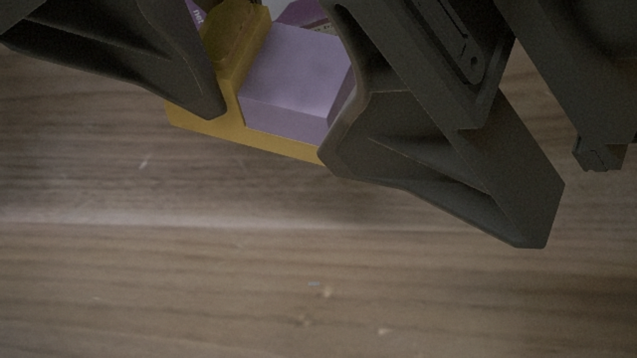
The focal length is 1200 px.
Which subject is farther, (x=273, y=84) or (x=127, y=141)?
(x=127, y=141)

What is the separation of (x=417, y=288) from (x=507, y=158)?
0.600 feet

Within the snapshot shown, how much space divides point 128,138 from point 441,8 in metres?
0.267

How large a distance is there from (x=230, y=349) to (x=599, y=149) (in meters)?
0.206

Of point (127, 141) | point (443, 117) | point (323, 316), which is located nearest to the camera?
point (443, 117)

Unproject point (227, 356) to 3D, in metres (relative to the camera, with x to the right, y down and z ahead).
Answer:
(-0.035, 0.067, 0.457)

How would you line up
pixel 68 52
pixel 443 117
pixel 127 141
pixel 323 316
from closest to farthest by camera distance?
pixel 443 117 < pixel 68 52 < pixel 323 316 < pixel 127 141

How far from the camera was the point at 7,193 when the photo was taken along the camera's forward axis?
0.490 metres

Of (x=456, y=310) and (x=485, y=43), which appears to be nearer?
(x=485, y=43)

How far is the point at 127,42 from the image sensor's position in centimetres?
36.5

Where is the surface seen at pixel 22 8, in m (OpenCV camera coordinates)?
(-0.084, -0.048, 0.341)

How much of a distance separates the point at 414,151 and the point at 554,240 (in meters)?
0.177

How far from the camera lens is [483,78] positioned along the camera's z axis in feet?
0.900

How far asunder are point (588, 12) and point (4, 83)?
315 mm

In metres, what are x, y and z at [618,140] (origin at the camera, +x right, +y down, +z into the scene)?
(0.072, -0.009, 0.289)

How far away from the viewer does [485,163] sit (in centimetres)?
28.4

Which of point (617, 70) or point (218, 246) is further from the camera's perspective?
point (218, 246)

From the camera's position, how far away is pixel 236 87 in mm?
389

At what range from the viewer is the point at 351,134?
1.095 feet

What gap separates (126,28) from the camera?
1.199 feet

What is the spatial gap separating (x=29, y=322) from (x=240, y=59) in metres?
0.150

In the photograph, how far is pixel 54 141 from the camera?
501 millimetres

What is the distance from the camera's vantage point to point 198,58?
0.368 m
